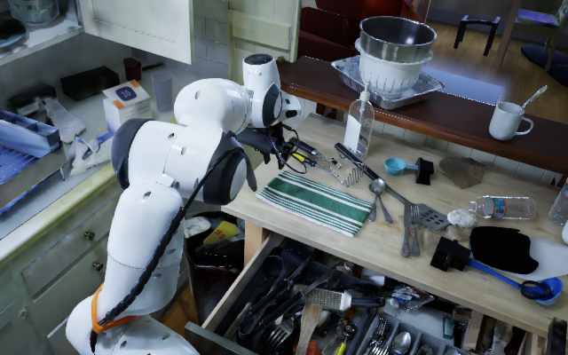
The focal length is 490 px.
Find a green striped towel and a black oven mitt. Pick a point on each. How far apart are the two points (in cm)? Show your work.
Green striped towel: pixel (298, 200), depth ≈ 147.8 cm
Black oven mitt: pixel (516, 255), depth ≈ 134.5 cm
Gap in the image plane ≈ 60.9 cm
Depth gap = 147.8 - 134.5 = 13.3 cm
Distance = √(gap in the image plane² + depth gap²) = √(60.9² + 13.3²) = 62.3 cm
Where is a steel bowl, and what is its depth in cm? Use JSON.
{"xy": [398, 37], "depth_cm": 176.0}
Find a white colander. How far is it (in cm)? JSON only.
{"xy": [372, 68], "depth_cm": 163.7}
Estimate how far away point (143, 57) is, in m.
2.23
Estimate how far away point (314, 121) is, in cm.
187.6
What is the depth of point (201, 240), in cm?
201.8
